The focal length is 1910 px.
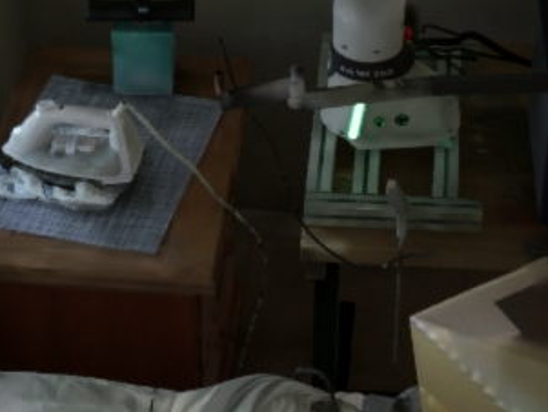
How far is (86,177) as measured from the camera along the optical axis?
315.1 centimetres

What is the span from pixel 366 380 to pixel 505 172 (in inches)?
30.94

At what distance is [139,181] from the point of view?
321.8 cm

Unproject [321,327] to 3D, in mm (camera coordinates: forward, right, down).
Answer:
(3363, 83, 213)

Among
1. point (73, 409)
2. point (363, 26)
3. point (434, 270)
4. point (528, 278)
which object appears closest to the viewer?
point (528, 278)

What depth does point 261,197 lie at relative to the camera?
4.058m

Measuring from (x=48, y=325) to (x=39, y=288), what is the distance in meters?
0.078

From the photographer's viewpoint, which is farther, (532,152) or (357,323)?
(357,323)

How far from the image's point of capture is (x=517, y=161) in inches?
122.45

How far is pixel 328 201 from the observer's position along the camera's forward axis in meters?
2.973

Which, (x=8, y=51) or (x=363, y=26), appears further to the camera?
(x=8, y=51)

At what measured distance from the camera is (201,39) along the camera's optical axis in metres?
3.832

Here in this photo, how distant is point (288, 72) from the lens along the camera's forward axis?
12.656 feet

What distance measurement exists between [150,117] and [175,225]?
12.24 inches

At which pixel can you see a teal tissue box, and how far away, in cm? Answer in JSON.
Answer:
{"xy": [139, 53], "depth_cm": 336.9}

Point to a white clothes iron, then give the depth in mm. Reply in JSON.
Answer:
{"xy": [28, 143], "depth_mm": 3171}

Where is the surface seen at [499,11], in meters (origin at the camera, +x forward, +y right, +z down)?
(3.723, 0.437, -0.375)

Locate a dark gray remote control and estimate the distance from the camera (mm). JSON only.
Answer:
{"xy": [175, 11], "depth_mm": 3358}

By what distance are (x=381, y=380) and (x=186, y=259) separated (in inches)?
31.92

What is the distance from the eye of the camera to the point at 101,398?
2.769 meters
